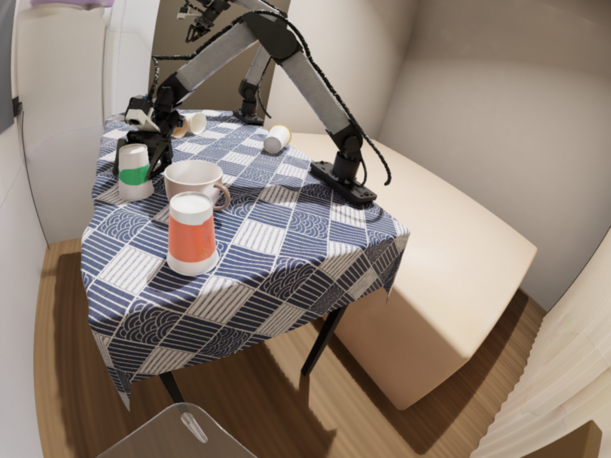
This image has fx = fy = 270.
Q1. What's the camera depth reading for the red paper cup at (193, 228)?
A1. 30.2 centimetres

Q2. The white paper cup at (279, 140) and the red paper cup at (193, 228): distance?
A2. 51.4 centimetres

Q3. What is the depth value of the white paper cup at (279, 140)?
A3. 74.6 centimetres

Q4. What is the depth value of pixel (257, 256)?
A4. 39.8 centimetres

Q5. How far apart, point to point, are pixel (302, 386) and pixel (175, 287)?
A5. 85.0 centimetres

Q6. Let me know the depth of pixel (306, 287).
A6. 43.4 centimetres

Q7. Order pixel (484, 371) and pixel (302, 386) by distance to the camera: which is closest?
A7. pixel (302, 386)

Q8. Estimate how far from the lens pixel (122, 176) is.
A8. 40.8 centimetres

